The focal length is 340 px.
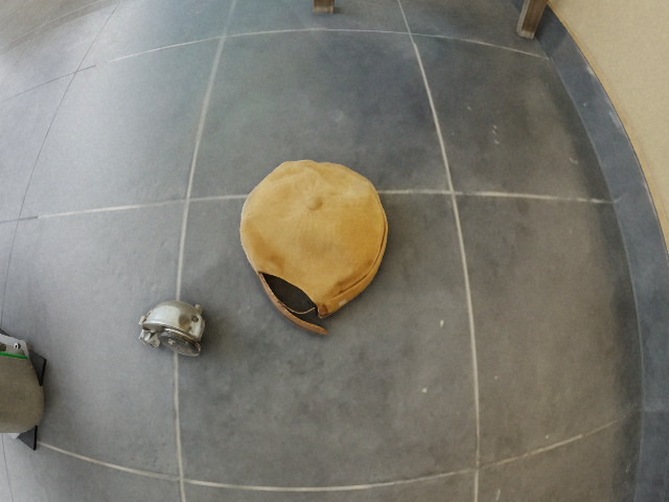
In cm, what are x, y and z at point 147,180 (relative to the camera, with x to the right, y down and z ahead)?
(-30.3, -11.5, 47.9)

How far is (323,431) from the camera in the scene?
0.379m

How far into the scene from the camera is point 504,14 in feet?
2.201

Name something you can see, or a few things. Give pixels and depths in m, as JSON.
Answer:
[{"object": "wooden chair", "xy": [534, 9], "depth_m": 0.554}, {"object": "mustard-yellow cap", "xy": [316, 241], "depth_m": 0.372}, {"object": "silver metal fitting", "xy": [182, 338], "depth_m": 0.358}]

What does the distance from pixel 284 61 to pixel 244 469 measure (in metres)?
0.674

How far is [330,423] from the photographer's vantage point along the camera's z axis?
1.256 feet

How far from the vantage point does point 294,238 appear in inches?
14.65

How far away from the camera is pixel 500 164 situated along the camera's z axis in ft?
1.661

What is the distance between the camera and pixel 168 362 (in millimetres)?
397

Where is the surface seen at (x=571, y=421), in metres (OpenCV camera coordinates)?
(0.364, 0.263, 0.379)

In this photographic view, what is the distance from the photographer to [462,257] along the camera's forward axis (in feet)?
1.490

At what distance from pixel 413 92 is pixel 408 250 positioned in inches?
11.87

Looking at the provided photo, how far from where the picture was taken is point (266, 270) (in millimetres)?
384

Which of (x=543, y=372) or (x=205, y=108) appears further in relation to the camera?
(x=205, y=108)

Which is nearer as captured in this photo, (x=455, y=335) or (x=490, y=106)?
(x=455, y=335)

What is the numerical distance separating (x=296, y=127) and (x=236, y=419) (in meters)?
0.441

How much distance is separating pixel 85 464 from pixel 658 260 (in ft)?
3.227

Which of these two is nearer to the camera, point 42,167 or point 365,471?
point 365,471
